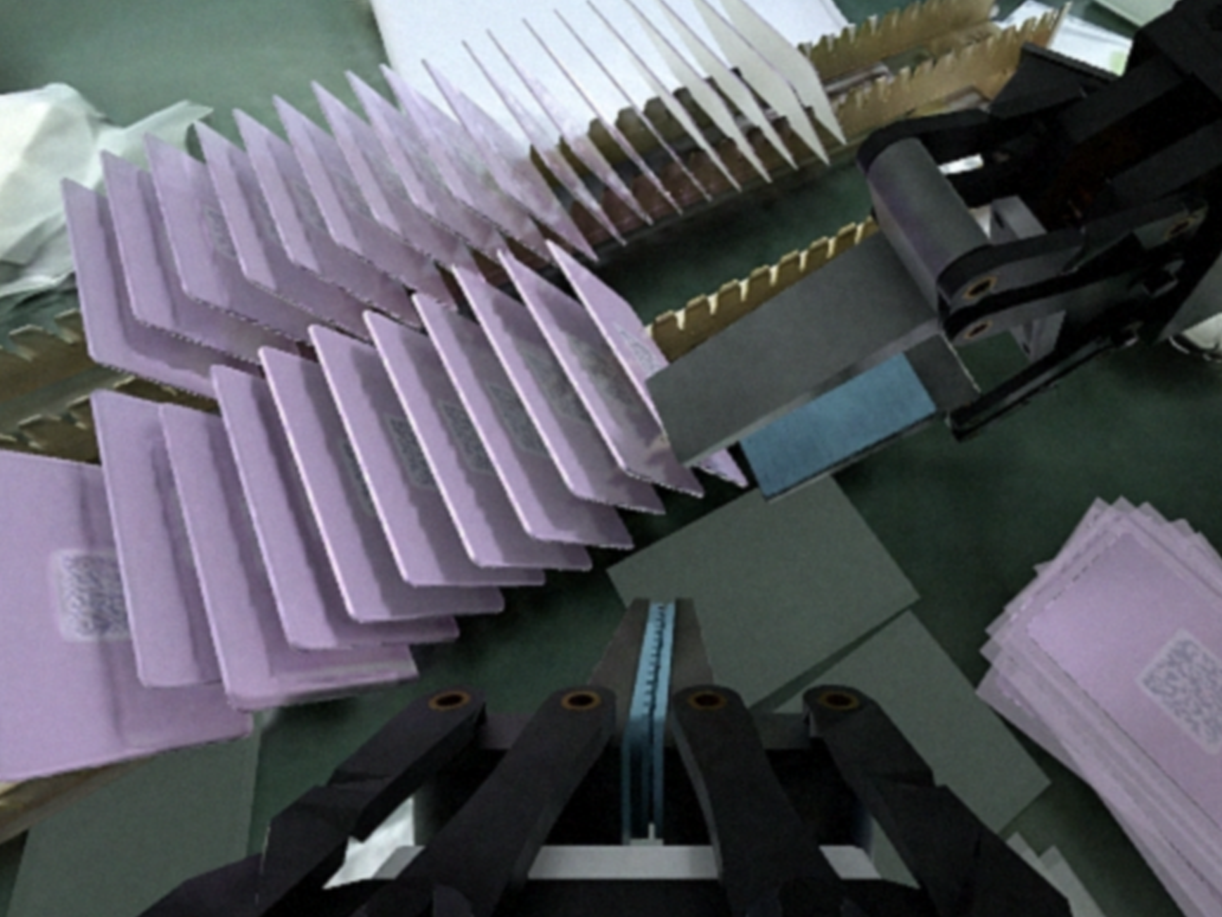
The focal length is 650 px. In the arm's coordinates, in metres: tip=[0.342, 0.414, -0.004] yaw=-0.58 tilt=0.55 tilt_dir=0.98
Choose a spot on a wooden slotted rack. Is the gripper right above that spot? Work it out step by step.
Wooden slotted rack: pixel (948, 17)
Spot straight below the gripper: (668, 678)
Offset right in the image ≈ 0.149 m
Offset up in the image ≈ 0.335 m
Image right, in the arm's axes = (cos(yaw), sin(yaw)) = (cos(-0.58), sin(-0.58)) = (0.836, -0.548)
Image up, in the arm's axes = (-sin(yaw), cos(yaw)) = (0.548, 0.836)
Move = offset right × image right + offset up × image up = 0.149 × (0.836, -0.548) + 0.335 × (0.548, 0.836) = (0.308, 0.198) m
New position = tip + move = (0.342, 0.414) + (0.308, 0.198) = (0.650, 0.612) m
Distance to move = √(0.308² + 0.198²) = 0.366 m
Lined up (within 0.02 m)? 0.366 ≥ 0.02, so no
